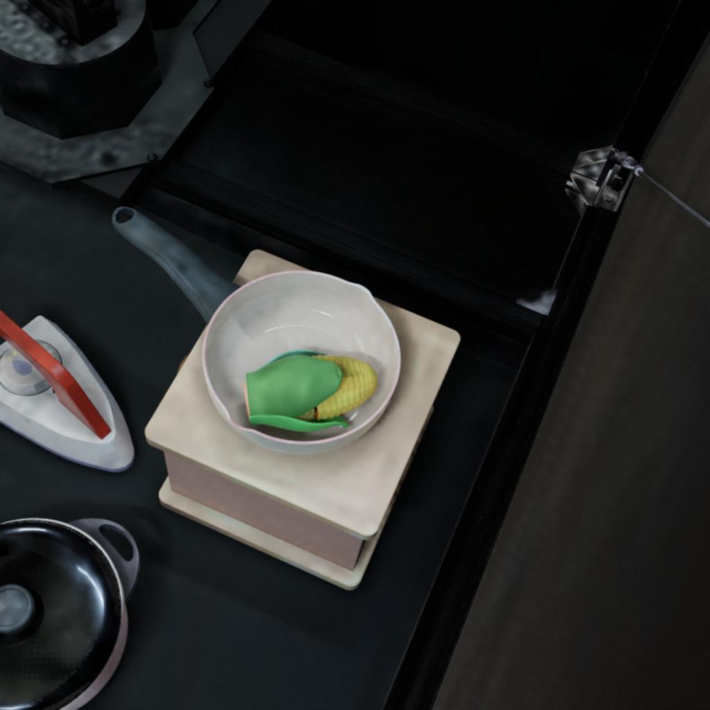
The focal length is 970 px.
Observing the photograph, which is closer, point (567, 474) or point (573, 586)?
point (573, 586)

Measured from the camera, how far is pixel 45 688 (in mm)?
531

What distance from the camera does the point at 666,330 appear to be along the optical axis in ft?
1.150

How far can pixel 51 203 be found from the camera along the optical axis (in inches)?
30.16

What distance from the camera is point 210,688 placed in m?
0.605

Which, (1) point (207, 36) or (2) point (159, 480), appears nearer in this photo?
(2) point (159, 480)

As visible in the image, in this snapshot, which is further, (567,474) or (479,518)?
(479,518)

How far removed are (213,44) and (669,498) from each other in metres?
0.679

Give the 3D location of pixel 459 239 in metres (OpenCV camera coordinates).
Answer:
(0.085, -0.094, 0.790)

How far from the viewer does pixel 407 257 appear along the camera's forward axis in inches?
29.62

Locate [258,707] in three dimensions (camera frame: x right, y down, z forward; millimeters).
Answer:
(-60, 219, 602)

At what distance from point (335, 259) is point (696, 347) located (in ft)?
1.607

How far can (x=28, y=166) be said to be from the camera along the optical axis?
73.9 cm

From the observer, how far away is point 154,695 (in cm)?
60.0

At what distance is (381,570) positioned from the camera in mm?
651

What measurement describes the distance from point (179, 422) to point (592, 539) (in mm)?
308

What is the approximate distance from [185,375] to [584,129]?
1.374 feet
